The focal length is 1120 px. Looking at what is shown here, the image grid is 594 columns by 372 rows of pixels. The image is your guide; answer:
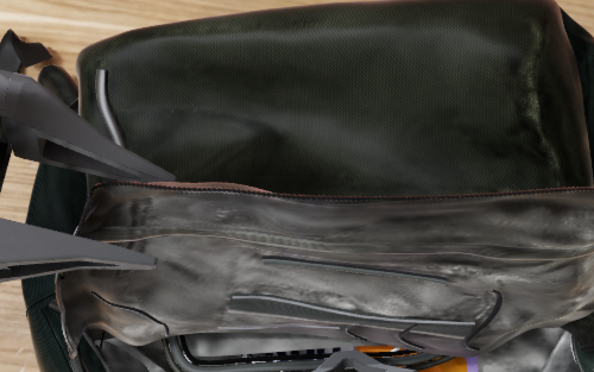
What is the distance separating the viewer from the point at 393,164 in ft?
2.20

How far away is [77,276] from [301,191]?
18.1 cm

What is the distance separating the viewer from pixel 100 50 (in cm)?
68.9

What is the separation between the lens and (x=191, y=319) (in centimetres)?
57.6

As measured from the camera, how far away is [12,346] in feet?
2.58

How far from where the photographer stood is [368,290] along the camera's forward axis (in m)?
0.56

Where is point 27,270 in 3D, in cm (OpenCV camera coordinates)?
(-11.6, 3.6, 48.1)

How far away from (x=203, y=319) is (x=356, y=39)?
19.3 cm

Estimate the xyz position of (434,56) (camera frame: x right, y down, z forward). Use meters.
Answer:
(0.080, -0.075, 0.654)

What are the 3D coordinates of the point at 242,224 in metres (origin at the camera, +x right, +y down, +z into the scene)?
(-0.024, 0.017, 0.490)

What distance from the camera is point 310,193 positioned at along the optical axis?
2.199 ft

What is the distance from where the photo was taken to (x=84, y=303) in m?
0.56

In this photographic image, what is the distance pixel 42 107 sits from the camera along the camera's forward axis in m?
0.45

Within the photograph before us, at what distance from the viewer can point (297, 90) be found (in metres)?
0.68
